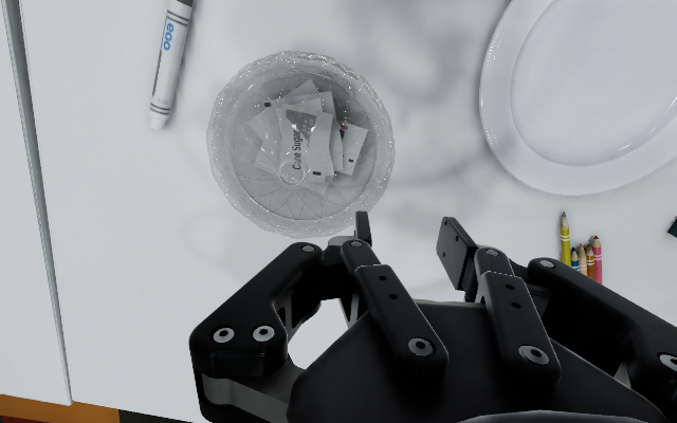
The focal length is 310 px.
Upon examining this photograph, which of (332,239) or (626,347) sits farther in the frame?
(332,239)

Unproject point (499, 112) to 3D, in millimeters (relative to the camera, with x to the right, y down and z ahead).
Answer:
(126, -77, 244)

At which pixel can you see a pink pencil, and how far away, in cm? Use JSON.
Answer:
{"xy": [598, 269], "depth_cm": 30.2}

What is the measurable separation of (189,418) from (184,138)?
377 mm

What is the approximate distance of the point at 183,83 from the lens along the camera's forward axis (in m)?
0.248

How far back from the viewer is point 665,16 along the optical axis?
223 mm

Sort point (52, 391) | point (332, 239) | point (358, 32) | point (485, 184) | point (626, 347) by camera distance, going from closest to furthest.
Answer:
point (626, 347) → point (332, 239) → point (358, 32) → point (485, 184) → point (52, 391)

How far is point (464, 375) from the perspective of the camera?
0.072 meters

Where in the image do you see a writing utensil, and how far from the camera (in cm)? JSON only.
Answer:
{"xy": [564, 244], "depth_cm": 29.2}

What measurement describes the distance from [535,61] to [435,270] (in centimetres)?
19.7

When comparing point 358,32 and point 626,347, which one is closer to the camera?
point 626,347

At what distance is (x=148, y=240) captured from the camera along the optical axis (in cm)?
30.7

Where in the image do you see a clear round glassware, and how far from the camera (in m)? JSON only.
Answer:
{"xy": [290, 171], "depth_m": 0.165}

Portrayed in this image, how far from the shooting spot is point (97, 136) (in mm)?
267

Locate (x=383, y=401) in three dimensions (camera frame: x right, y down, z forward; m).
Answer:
(0.009, 0.040, 0.065)

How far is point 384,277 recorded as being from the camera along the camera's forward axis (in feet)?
0.315

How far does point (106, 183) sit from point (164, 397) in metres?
0.289

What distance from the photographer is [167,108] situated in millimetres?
246

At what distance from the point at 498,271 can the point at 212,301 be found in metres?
0.307

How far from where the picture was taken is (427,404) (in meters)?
0.065
